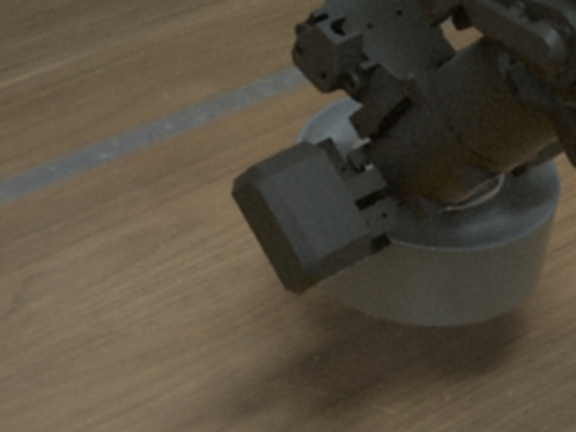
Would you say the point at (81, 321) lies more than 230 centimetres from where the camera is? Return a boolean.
false
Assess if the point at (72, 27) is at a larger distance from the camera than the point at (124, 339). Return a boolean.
true
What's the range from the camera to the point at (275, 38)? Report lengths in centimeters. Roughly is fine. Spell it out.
one hundred thirty-four centimetres
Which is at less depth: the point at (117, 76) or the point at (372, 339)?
the point at (372, 339)
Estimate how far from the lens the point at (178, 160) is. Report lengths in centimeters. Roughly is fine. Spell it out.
one hundred twenty-two centimetres
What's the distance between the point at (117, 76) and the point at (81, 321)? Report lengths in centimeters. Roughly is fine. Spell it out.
twenty-five centimetres
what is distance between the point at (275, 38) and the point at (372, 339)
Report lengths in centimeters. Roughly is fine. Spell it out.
thirty-two centimetres
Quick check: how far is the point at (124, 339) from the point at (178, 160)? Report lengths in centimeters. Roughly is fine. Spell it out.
seventeen centimetres
